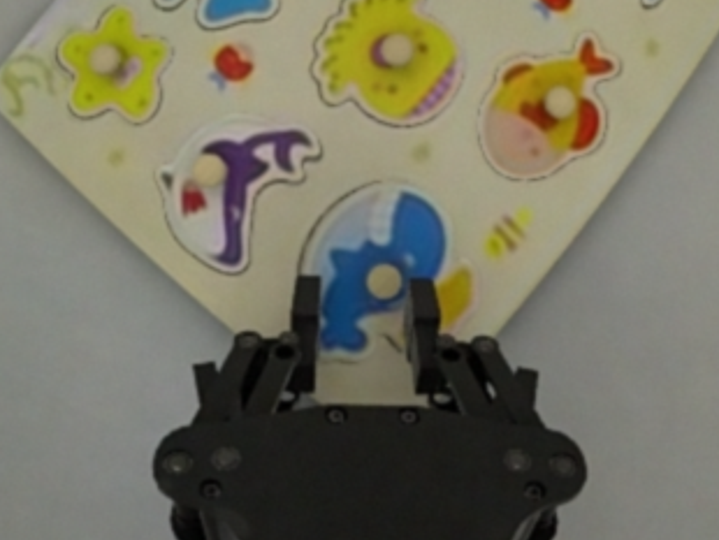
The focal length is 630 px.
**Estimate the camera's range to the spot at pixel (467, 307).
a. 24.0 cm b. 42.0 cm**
a

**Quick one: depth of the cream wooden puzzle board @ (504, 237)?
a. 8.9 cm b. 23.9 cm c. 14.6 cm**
b

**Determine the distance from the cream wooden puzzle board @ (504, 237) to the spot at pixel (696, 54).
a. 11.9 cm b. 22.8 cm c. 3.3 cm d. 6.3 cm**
a

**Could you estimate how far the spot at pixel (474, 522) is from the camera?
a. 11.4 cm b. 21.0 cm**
a

